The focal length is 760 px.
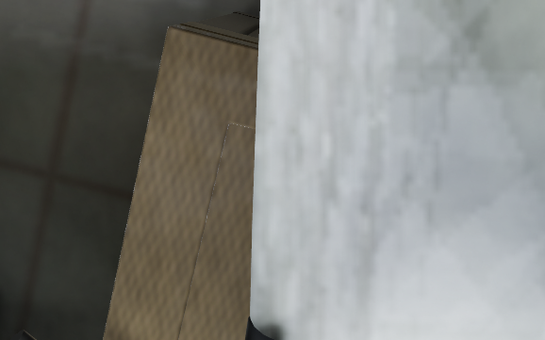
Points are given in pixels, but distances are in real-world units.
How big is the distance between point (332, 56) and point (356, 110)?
0.034 ft

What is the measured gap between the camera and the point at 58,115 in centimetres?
87.0

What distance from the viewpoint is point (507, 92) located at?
133mm

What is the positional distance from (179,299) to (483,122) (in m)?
0.353

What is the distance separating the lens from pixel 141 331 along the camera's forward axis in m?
0.469

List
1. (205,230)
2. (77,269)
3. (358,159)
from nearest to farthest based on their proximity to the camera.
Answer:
(358,159) → (205,230) → (77,269)

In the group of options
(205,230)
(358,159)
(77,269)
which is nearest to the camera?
(358,159)

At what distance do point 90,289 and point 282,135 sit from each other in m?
0.817

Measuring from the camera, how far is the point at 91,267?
906 millimetres

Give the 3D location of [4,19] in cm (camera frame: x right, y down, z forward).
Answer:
(-29.5, -16.6, 85.0)

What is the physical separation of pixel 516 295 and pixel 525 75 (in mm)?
41

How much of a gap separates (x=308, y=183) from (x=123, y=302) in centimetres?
35.0

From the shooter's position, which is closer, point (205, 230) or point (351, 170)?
point (351, 170)

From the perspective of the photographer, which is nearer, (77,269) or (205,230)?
(205,230)

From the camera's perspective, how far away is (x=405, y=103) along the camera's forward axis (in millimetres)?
132

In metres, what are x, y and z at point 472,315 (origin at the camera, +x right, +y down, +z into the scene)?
(0.038, 0.028, 0.142)

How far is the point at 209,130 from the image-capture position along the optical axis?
439 millimetres

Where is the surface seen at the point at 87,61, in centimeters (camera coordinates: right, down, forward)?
(-20.6, -12.1, 85.6)

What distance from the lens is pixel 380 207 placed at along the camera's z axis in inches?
5.37

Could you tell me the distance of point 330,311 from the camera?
0.466 ft

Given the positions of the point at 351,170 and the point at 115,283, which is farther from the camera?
the point at 115,283

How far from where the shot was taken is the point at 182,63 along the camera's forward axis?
43.1cm
